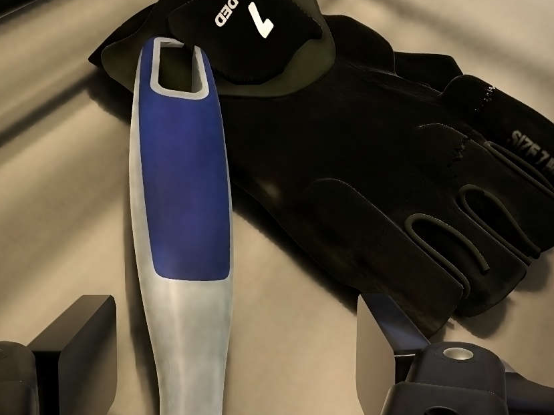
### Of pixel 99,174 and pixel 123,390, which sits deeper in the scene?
pixel 99,174

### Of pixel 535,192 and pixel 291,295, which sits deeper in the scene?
pixel 535,192

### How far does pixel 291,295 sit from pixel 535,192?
9.4 centimetres

